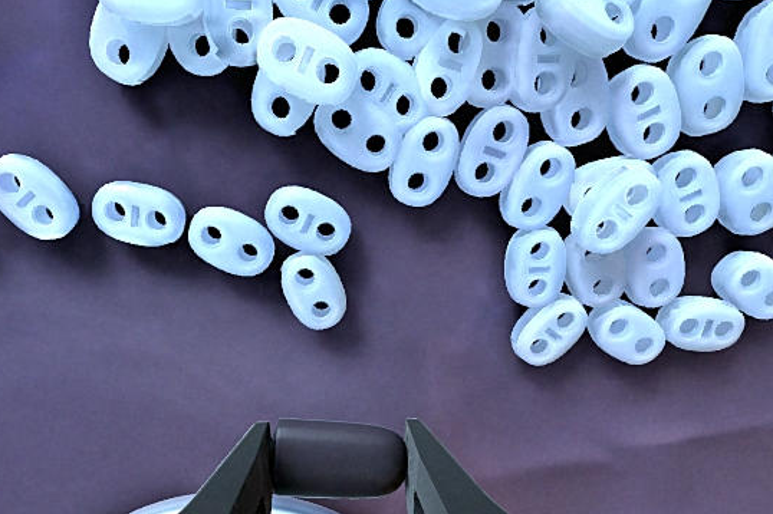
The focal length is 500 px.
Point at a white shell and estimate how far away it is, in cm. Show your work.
Pixel: (726, 78)
Edge pixels: (696, 38), (721, 130)
Span in pixels = √((721 − 696)² + (130 − 38)²) = 95 px
Actual span ≈ 2.2 cm
Depth = focal length × actual span / span in pixels = 500 × 2.2 / 95 = 11.6 cm
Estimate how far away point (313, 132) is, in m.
0.13
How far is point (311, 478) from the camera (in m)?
0.10
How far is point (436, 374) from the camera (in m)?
0.15
